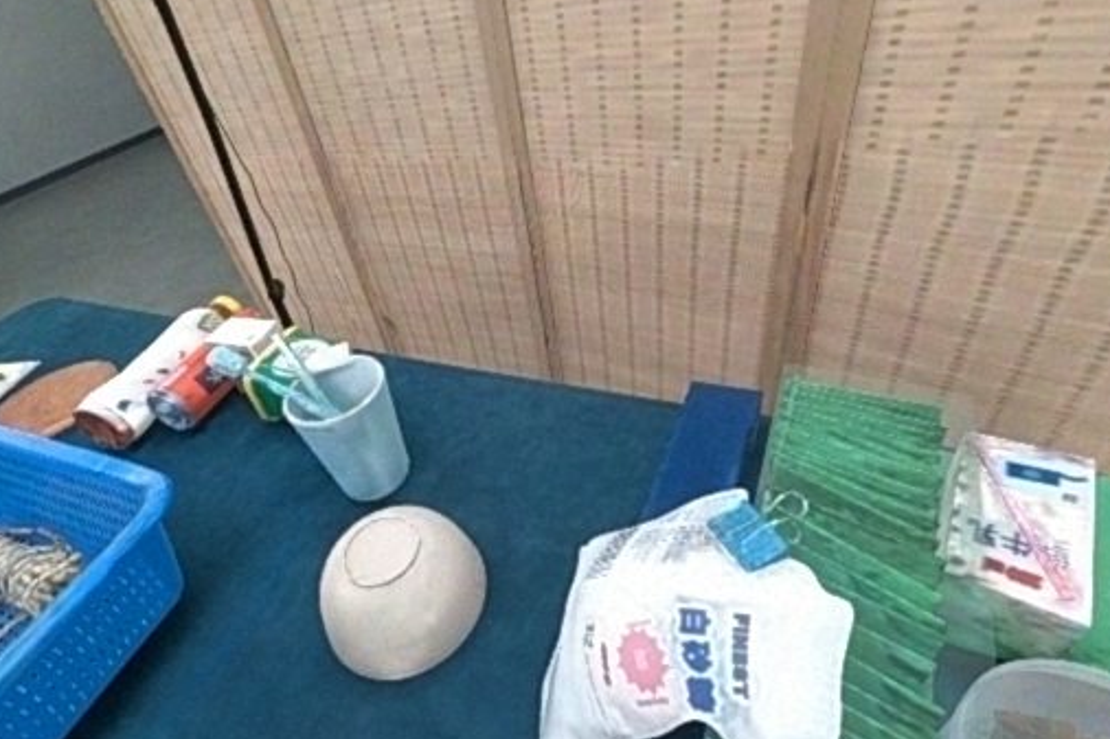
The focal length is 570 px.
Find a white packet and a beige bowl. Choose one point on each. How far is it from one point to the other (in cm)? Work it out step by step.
White packet: at (641, 593), depth ≈ 27.1 cm
Beige bowl: at (415, 595), depth ≈ 35.1 cm
Gap in the image plane ≈ 12.6 cm
Depth gap = 35.1 - 27.1 = 8.0 cm
Total distance = √(gap in the image plane² + depth gap²) = √(12.6² + 8.0²) = 14.9 cm
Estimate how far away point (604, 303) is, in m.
1.142
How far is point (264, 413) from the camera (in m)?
0.569
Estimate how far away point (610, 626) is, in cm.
27.6
